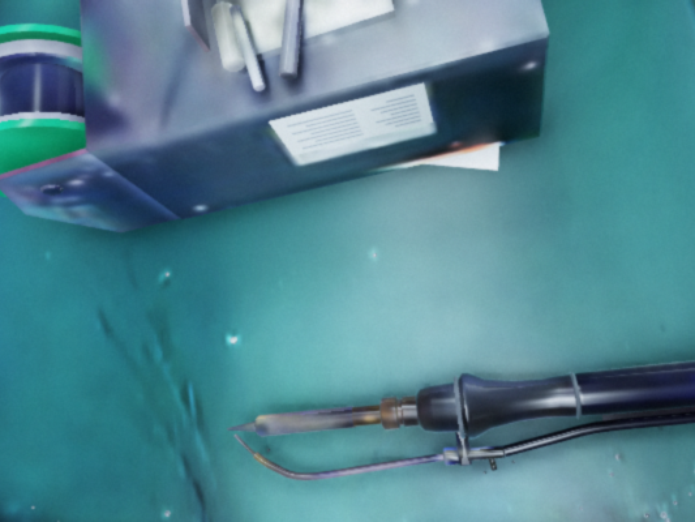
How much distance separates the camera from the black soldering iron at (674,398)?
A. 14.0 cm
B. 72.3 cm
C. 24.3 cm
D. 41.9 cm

C

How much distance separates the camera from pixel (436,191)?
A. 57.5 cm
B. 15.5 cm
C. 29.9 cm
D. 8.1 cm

C

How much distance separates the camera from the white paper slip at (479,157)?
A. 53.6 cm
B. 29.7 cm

B

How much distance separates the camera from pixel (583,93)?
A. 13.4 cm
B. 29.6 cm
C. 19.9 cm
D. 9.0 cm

B

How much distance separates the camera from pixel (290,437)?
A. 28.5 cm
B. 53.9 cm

A

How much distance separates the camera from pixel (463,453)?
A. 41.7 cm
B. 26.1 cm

B

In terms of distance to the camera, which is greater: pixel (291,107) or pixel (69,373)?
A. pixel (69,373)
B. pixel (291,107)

A

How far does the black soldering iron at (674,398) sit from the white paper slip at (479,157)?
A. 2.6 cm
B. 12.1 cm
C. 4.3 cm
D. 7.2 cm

B

